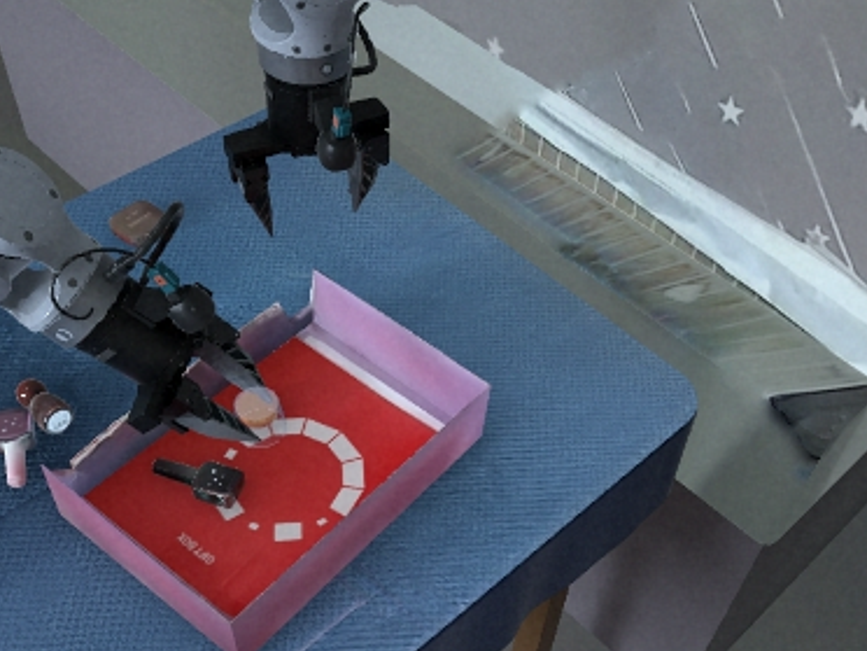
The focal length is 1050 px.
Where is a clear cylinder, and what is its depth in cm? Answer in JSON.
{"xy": [269, 425], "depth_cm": 86.5}
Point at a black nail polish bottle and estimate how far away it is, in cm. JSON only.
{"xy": [231, 481], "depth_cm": 91.9}
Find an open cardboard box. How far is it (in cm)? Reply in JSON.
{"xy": [455, 400], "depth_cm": 99.5}
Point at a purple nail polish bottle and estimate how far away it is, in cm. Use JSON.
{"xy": [19, 432], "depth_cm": 93.9}
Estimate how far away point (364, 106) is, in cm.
89.9
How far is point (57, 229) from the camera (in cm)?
73.3
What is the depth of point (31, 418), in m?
0.954
